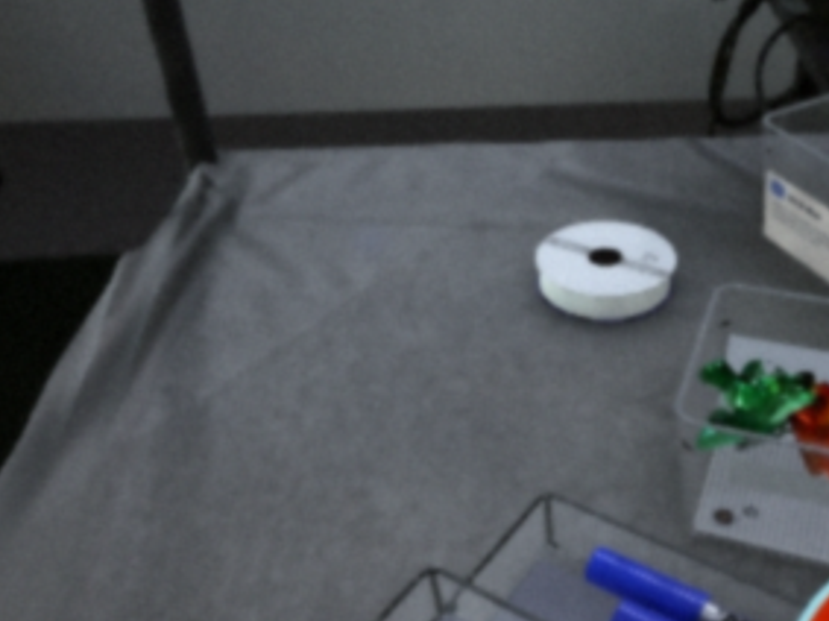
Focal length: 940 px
Do you know how wide the white roll @ 566,262 is? Answer in mm.
75
How far is the green bow @ 771,405 from where the picture was taken? Answer in mm.
392
I'd like the distance from the camera to the white roll @ 566,262. Answer in mm.
556
